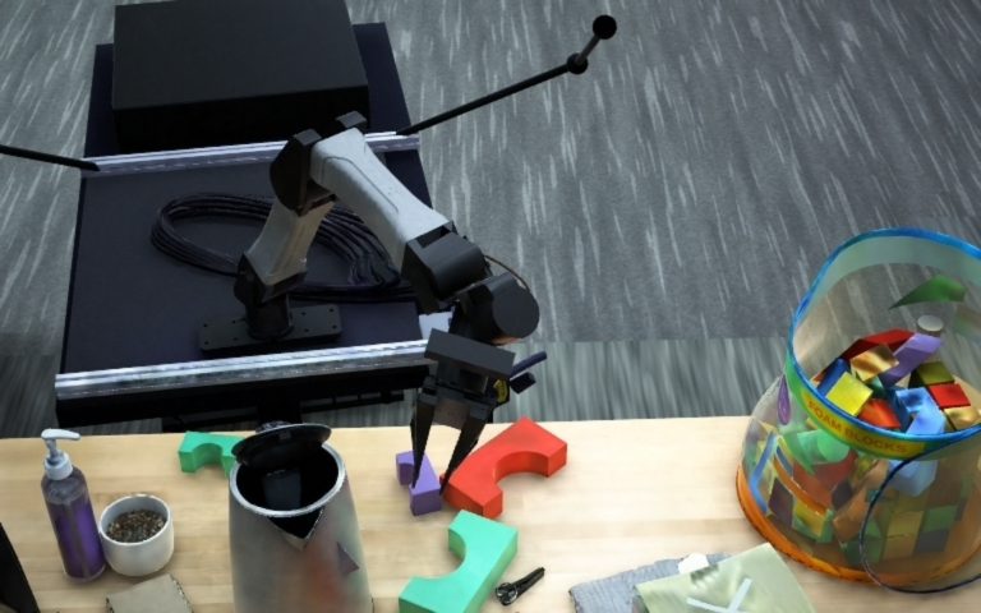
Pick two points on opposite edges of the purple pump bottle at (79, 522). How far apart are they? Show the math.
Physical size ≈ 4.7 cm
Edges: (52, 530), (95, 518)
Size in pixels = √((95 - 52)² + (530 - 518)²) = 45 px
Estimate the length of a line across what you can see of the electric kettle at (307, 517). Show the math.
Physical size ≈ 13.0 cm
Edges: (228, 521), (356, 515)
Size in pixels = √((356 - 228)² + (521 - 515)²) = 128 px
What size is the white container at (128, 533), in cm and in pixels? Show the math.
Physical size ≈ 9.4 cm
Edges: (129, 496), (147, 574)
Size in pixels = √((147 - 129)² + (574 - 496)²) = 80 px
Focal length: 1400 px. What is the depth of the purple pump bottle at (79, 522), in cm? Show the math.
Depth = focal length × physical size / size in pixels = 1400 × 4.7 / 45 = 146.2 cm
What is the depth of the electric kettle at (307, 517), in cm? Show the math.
Depth = focal length × physical size / size in pixels = 1400 × 13.0 / 128 = 142.2 cm
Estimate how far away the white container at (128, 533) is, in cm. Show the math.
Depth = focal length × physical size / size in pixels = 1400 × 9.4 / 80 = 164.5 cm
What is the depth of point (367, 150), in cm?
161.0
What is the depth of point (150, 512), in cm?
163.2
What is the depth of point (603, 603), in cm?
154.7
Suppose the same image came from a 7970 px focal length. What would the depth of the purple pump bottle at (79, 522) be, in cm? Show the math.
Depth = focal length × physical size / size in pixels = 7970 × 4.7 / 45 = 832.4 cm
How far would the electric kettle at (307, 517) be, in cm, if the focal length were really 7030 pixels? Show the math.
Depth = focal length × physical size / size in pixels = 7030 × 13.0 / 128 = 714.0 cm
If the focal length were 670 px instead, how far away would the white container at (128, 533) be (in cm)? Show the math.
Depth = focal length × physical size / size in pixels = 670 × 9.4 / 80 = 78.7 cm
